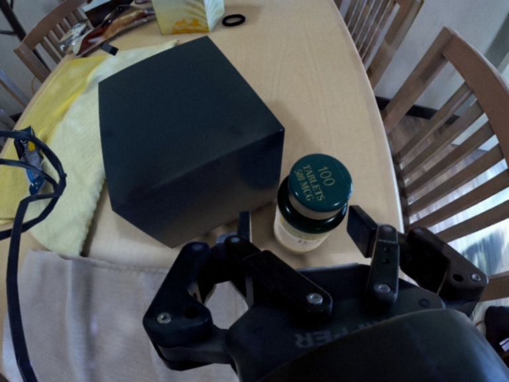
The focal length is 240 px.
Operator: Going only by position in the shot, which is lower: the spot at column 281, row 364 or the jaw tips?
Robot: the spot at column 281, row 364
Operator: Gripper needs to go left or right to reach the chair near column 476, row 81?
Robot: right
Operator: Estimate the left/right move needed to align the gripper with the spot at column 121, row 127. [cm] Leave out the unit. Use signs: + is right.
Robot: -13.1
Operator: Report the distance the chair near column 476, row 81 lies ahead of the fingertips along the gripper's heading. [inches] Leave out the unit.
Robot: 5.4
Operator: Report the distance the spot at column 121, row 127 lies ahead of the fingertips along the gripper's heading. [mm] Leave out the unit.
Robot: 7
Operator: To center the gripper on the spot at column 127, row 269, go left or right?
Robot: left
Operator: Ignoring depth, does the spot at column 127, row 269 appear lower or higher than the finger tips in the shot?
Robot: lower
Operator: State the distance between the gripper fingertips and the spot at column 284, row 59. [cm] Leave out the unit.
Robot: 29.5
